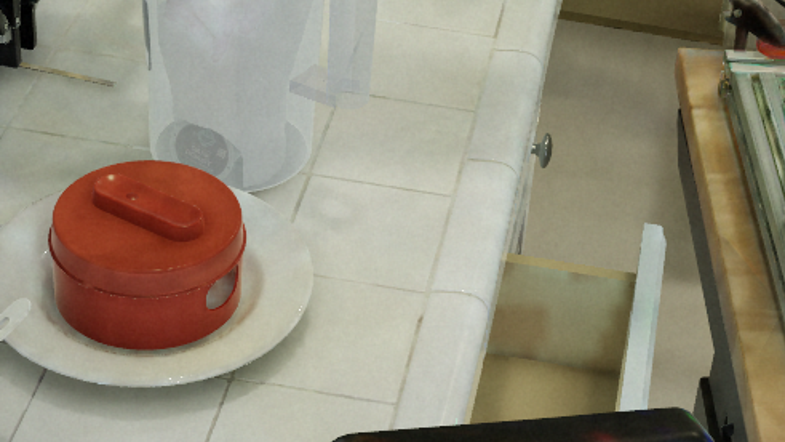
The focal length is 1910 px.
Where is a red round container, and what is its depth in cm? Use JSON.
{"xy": [184, 229], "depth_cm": 117.4}
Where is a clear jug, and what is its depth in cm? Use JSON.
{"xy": [232, 100], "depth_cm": 129.0}
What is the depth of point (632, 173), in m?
3.027
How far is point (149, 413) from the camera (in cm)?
115.3
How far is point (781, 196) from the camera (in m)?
1.546
